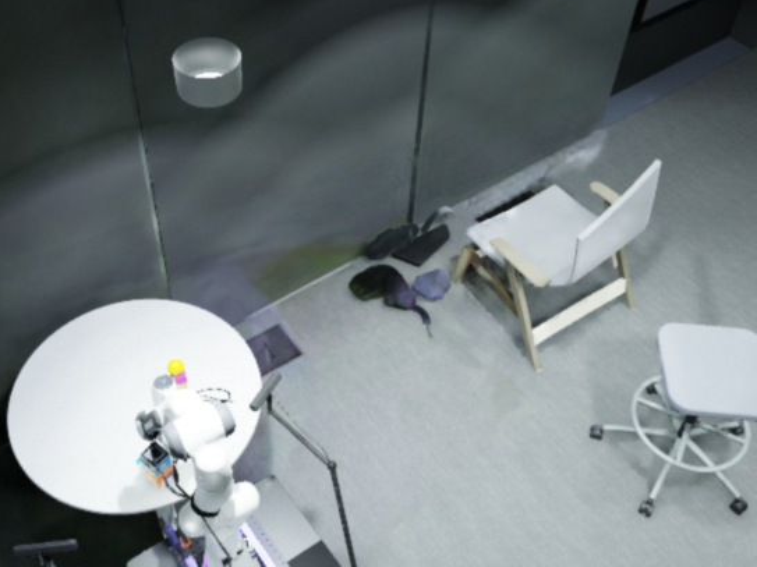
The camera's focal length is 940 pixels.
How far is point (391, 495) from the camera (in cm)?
423.4
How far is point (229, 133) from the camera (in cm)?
400.2
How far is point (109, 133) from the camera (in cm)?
362.6
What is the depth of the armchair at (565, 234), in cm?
489.1
